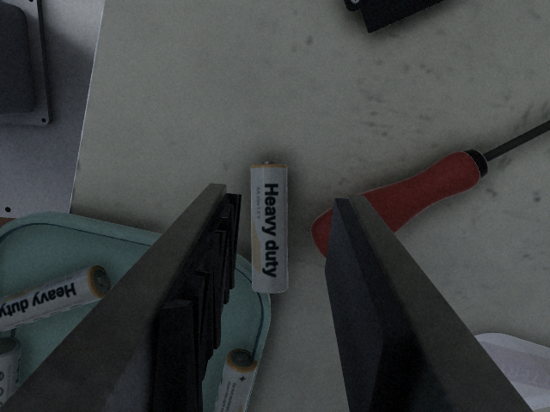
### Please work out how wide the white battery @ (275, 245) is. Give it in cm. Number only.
1.4

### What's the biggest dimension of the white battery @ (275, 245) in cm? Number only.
5.0

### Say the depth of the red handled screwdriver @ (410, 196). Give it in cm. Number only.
14.1

